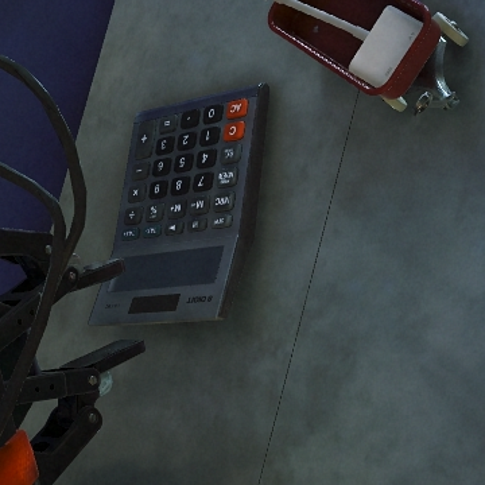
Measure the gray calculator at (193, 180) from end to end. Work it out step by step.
True span ≈ 14.0 cm
Endpoints: (161, 323), (214, 93)
Span in pixels = √((214 − 161)² + (323 − 93)²) = 236 px
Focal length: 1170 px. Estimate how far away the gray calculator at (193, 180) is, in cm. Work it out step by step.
Depth = focal length × true span ÷ span in pixels = 1170 × 14.0 ÷ 236 = 69.4 cm
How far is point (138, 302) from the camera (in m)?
0.66
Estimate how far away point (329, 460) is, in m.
0.57
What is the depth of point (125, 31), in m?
0.77
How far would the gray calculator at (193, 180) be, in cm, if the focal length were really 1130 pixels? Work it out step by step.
Depth = focal length × true span ÷ span in pixels = 1130 × 14.0 ÷ 236 = 67.0 cm
